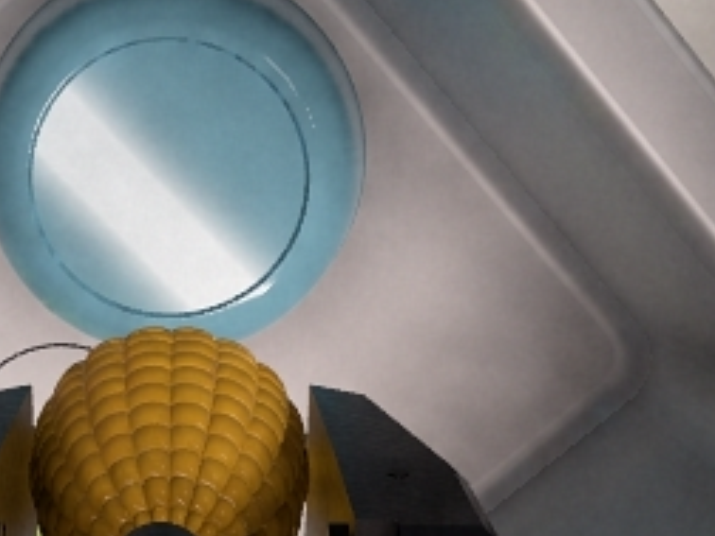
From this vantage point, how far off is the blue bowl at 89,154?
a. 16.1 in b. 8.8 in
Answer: b. 8.8 in
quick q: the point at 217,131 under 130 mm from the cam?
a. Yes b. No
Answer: b. No
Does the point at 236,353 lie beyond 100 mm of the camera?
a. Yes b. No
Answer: a. Yes
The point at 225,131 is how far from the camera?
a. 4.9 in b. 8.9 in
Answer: b. 8.9 in
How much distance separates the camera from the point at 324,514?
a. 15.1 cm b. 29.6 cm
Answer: a. 15.1 cm
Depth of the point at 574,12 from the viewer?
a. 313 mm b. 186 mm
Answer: b. 186 mm
